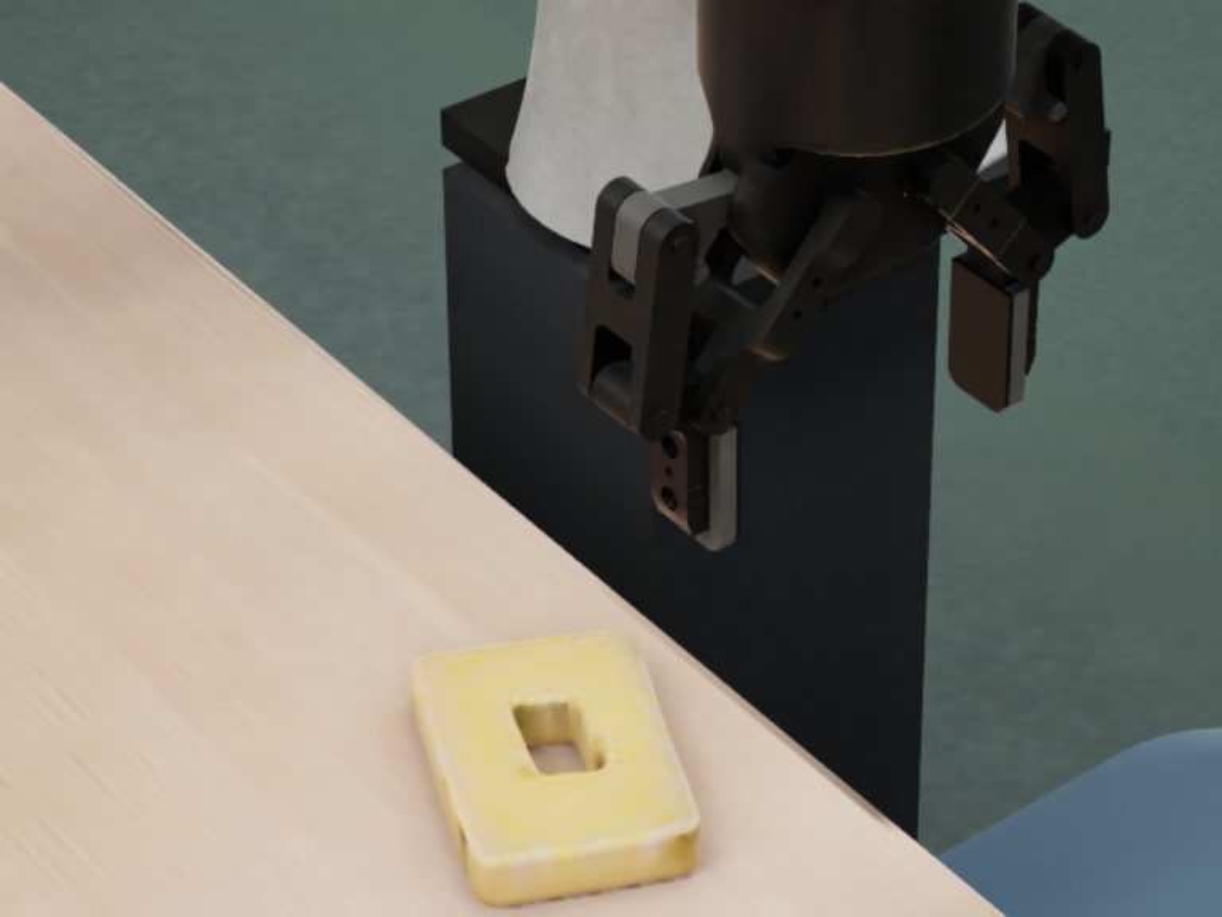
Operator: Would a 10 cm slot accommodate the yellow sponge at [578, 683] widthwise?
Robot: yes
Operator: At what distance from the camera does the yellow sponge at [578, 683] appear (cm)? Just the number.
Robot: 155
